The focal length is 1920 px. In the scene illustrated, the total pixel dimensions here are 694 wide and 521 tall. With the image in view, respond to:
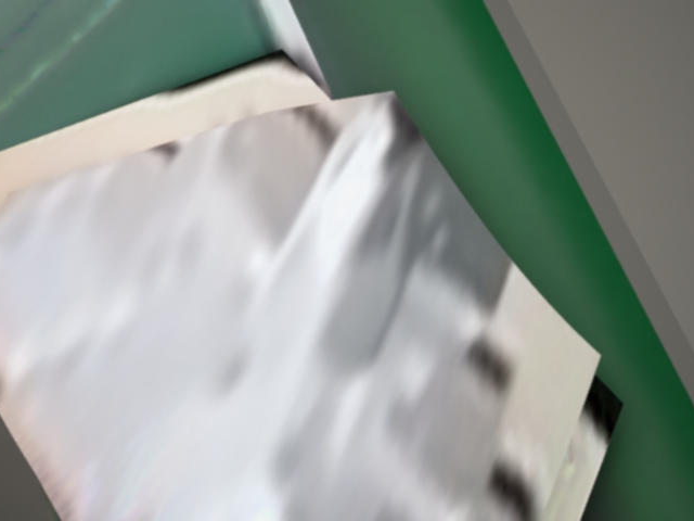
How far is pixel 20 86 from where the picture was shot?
4.762 ft

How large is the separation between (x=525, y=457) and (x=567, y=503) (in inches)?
1.60

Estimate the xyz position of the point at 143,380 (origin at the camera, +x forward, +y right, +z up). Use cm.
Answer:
(130.3, -13.8, -8.1)

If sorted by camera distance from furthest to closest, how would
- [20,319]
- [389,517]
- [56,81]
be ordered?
[56,81] > [20,319] > [389,517]

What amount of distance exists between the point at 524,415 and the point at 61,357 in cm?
31.8

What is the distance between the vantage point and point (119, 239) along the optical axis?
53.51 inches

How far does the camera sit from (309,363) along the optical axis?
1.31 metres

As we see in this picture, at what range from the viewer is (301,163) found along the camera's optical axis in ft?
4.55

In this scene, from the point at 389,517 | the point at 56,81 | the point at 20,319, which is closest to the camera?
the point at 389,517

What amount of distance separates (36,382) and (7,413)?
0.094ft

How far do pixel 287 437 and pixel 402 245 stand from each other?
166 millimetres

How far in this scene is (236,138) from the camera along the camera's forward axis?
139.9 cm

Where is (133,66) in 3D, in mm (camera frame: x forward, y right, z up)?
(1459, -162, 147)

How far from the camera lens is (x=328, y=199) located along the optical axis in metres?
1.37

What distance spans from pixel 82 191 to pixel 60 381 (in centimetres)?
15.3

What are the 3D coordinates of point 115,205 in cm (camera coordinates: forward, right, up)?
(137.3, -16.5, 3.9)

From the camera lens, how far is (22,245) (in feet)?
4.46

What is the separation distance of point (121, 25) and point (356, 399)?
0.38 m

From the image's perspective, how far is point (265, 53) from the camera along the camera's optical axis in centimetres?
146.3

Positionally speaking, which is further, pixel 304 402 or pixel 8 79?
pixel 8 79

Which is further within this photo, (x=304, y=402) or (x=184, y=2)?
(x=184, y=2)

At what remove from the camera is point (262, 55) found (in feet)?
4.78

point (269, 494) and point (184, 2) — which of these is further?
point (184, 2)
